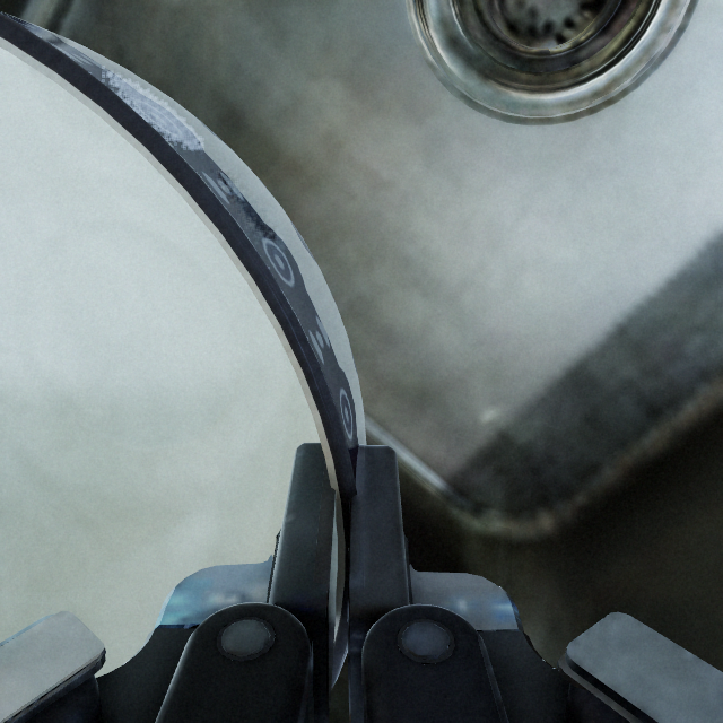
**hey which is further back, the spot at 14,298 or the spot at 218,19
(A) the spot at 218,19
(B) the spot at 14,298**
(A) the spot at 218,19

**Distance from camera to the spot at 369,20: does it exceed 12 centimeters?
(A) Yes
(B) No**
(A) Yes

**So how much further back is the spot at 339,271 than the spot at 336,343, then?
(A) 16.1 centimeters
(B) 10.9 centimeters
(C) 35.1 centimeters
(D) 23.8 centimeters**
(D) 23.8 centimeters

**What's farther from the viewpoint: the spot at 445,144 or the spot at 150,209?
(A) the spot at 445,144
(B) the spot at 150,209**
(A) the spot at 445,144

